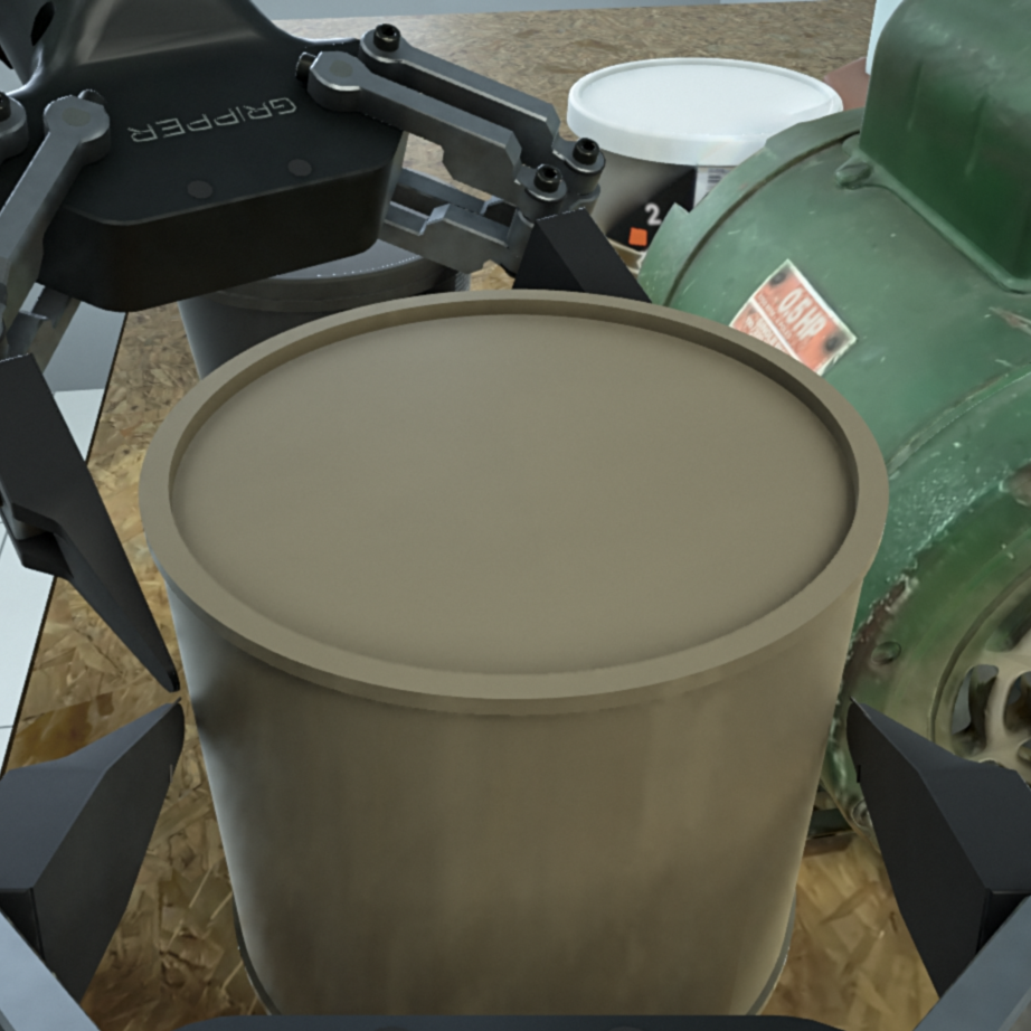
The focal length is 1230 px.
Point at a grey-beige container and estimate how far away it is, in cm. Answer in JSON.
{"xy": [546, 674], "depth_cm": 14.0}
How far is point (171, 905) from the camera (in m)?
0.36
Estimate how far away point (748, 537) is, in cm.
16.6
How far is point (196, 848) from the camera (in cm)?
37.7
